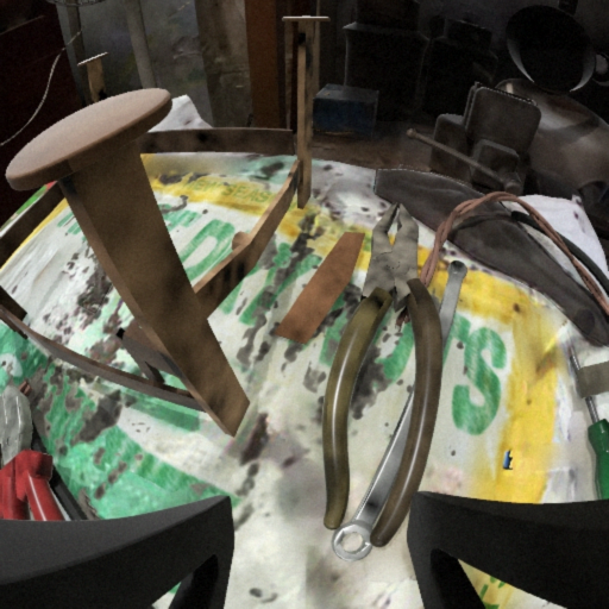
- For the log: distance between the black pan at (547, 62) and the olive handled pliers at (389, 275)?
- About 546 mm.
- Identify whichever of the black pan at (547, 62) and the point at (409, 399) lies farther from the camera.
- The black pan at (547, 62).
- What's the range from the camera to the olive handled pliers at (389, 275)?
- About 182 mm.
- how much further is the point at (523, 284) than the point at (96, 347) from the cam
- About 30 mm.
